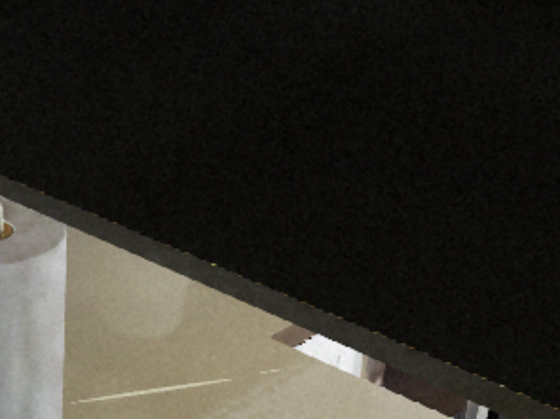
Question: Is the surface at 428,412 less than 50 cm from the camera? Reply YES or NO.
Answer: NO

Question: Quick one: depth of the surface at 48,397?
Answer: 84.0 cm

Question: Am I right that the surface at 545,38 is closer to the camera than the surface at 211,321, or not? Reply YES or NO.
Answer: YES

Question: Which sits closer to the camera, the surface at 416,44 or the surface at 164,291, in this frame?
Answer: the surface at 416,44

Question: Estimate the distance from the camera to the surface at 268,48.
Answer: 43.0 cm

